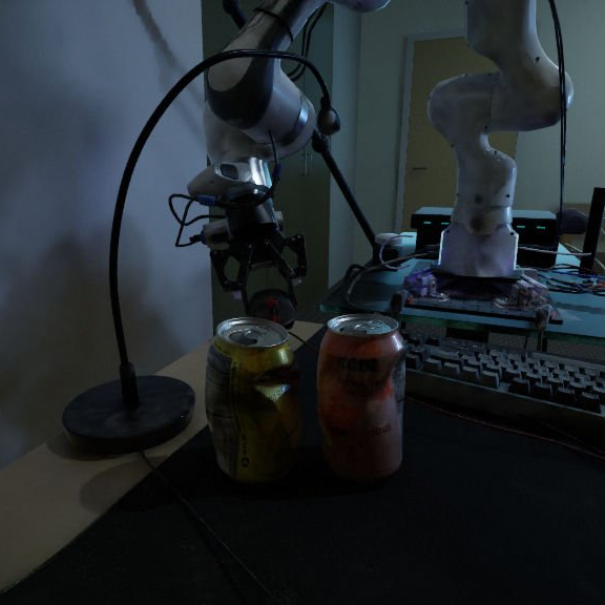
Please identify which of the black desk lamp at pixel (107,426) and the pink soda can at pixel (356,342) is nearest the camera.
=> the pink soda can
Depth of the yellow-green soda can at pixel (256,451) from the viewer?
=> 32.5 cm
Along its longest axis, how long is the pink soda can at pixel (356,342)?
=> 13.0 cm
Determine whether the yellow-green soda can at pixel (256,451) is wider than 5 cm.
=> yes
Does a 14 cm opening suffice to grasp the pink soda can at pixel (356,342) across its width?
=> yes
